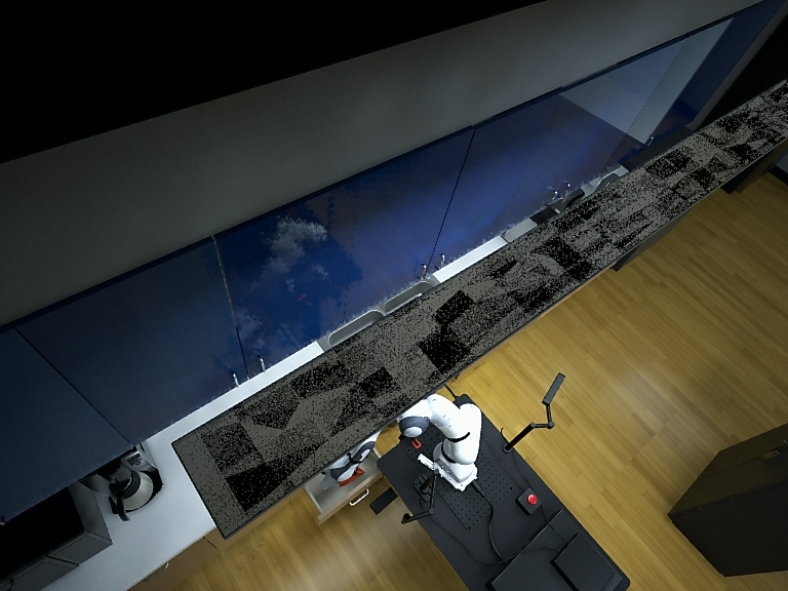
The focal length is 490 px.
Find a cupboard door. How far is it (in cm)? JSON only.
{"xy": [588, 171], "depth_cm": 267.2}
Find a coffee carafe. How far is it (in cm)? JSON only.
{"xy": [135, 485], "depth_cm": 199.2}
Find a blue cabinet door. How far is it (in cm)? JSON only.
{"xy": [382, 255], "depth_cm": 182.9}
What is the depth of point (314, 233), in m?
1.438
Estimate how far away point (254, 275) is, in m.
1.403
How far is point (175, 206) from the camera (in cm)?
106.5
